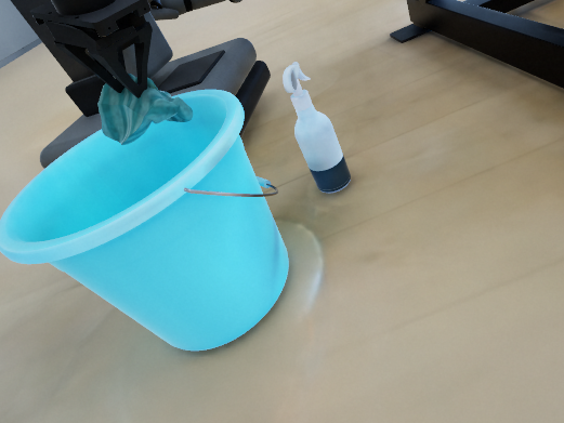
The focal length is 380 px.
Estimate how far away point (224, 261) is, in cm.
47.3
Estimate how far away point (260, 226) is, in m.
0.525
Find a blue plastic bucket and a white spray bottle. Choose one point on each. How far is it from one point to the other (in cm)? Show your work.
Blue plastic bucket: at (204, 205), depth ≈ 42.6 cm
White spray bottle: at (312, 133), depth ≈ 65.3 cm
Difference across the image ≈ 16.2 cm
Depth difference = 65.3 - 42.6 = 22.7 cm
Distance = sqrt(difference across the image^2 + depth difference^2) = sqrt(16.2^2 + 22.7^2) = 27.9 cm
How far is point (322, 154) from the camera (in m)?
0.675
